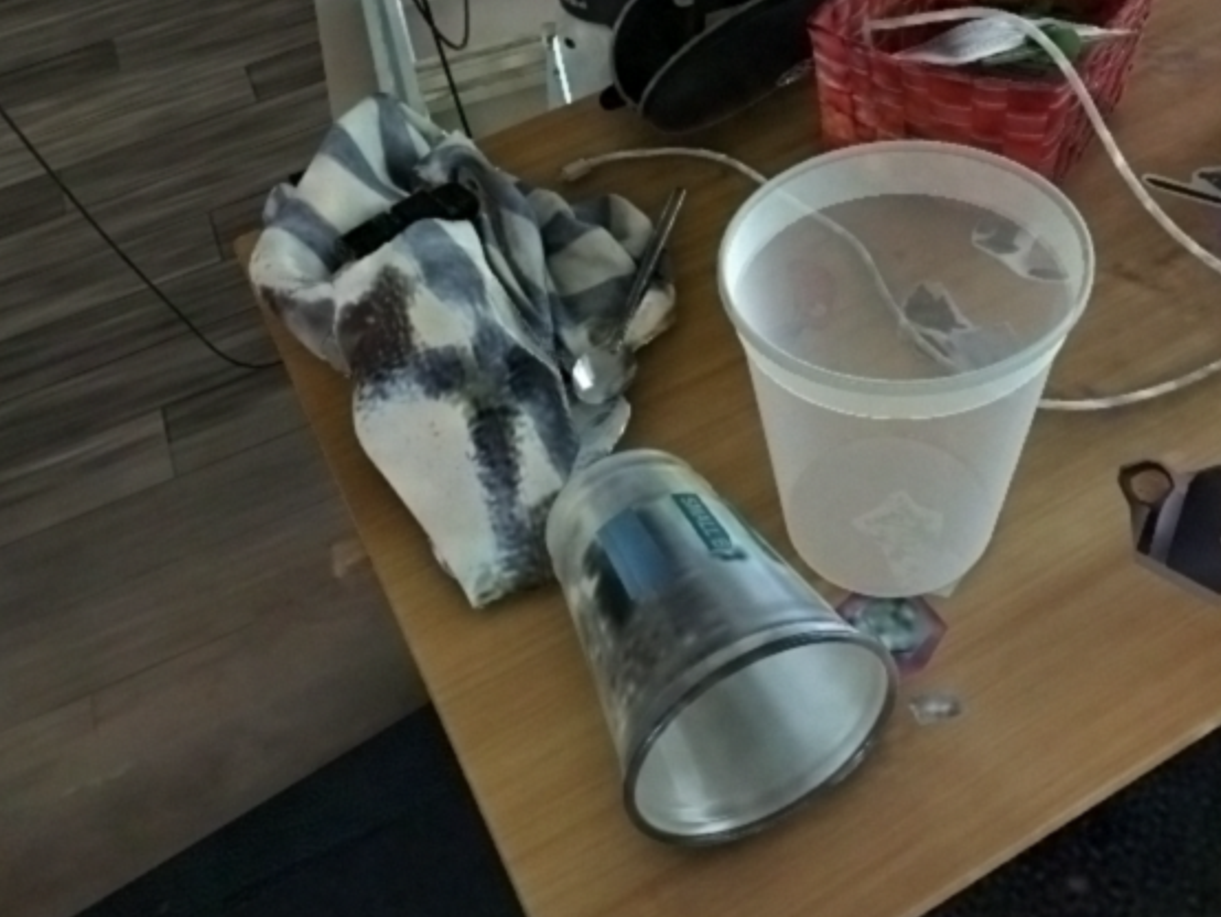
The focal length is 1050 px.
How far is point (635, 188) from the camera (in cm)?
58.7
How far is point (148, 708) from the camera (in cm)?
152.0
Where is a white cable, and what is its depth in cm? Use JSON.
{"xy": [1107, 402], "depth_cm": 44.1}
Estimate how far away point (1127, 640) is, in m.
0.394
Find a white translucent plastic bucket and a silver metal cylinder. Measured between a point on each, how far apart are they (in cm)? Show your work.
White translucent plastic bucket: pixel (891, 265), depth ≈ 39.7 cm
Silver metal cylinder: pixel (642, 565), depth ≈ 34.1 cm
Difference across the image ≈ 14.3 cm
Depth difference = 39.7 − 34.1 = 5.6 cm
Distance = √(difference across the image² + depth difference²) = √(14.3² + 5.6²) = 15.4 cm
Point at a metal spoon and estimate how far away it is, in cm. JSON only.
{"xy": [604, 369], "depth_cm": 49.1}
